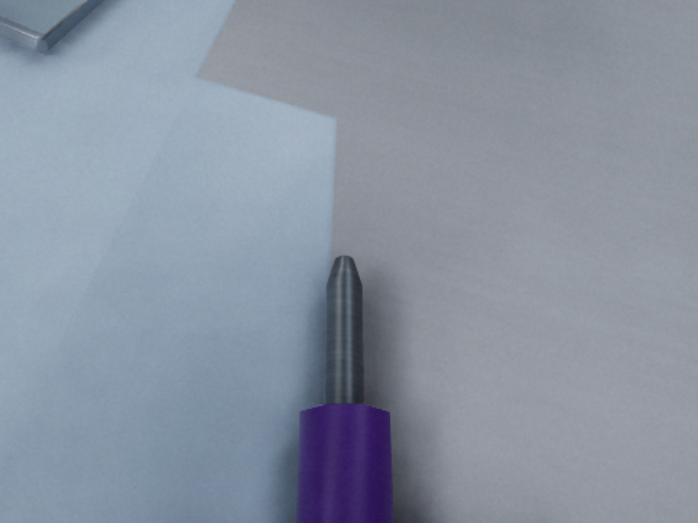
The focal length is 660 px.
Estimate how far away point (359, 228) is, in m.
0.141
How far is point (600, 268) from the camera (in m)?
0.136
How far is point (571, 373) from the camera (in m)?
0.124
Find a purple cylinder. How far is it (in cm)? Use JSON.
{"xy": [338, 502], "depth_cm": 9.9}
